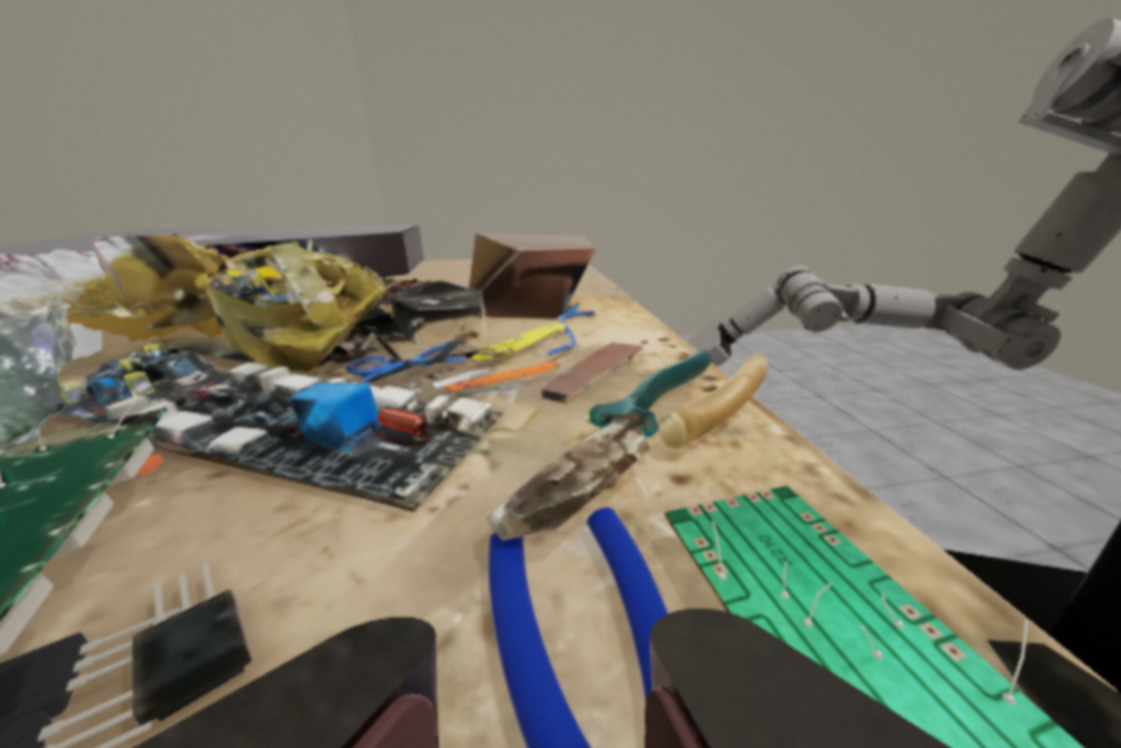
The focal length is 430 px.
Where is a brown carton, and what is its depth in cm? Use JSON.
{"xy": [513, 288], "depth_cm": 37.2}
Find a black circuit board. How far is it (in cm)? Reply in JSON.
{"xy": [287, 427], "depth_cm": 21.3}
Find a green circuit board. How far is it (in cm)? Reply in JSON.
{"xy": [2, 516], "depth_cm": 13.0}
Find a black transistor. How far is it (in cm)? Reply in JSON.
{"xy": [169, 649], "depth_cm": 10.6}
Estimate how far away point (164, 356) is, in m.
0.263
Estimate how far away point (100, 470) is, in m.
0.147
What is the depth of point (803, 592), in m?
0.118
